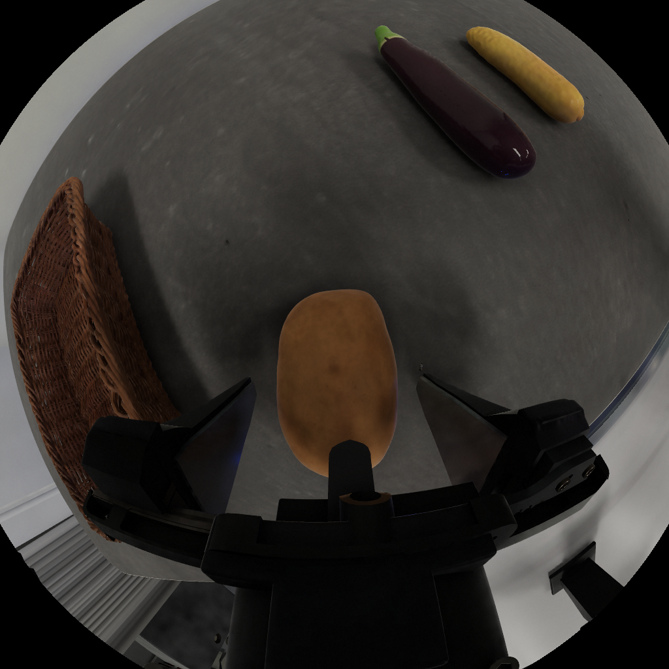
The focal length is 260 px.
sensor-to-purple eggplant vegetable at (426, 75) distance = 10.6 cm
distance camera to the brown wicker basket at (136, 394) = 13.0 cm
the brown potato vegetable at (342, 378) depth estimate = 9.5 cm
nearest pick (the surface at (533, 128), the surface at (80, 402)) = the surface at (533, 128)
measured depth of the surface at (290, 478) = 16.1 cm
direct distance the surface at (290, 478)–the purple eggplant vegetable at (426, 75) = 28.8 cm
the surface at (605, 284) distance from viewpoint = 12.5 cm
